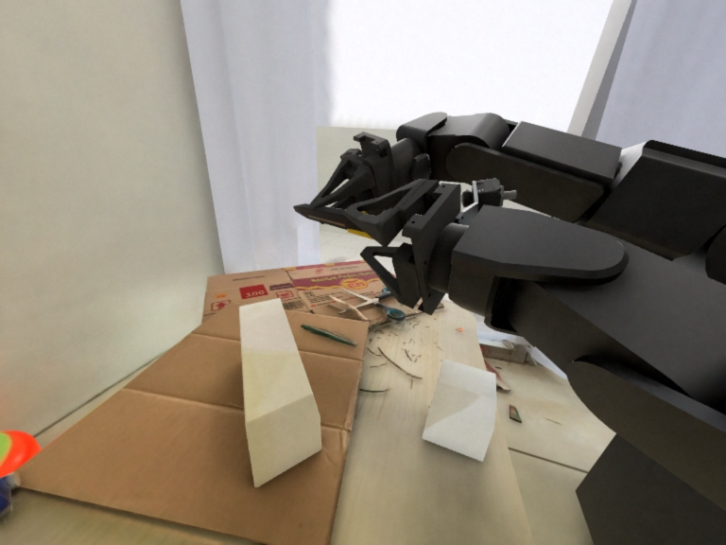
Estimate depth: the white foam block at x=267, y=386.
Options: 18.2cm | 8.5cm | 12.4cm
18.2cm
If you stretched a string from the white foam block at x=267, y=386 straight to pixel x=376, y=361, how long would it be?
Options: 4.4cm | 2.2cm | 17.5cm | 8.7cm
17.5cm
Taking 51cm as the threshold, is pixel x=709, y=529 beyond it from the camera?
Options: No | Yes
No
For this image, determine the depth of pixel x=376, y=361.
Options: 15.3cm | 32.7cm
32.7cm
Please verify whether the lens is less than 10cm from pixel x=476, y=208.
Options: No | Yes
No
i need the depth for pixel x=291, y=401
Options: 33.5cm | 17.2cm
17.2cm
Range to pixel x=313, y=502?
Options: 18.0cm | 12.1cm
18.0cm
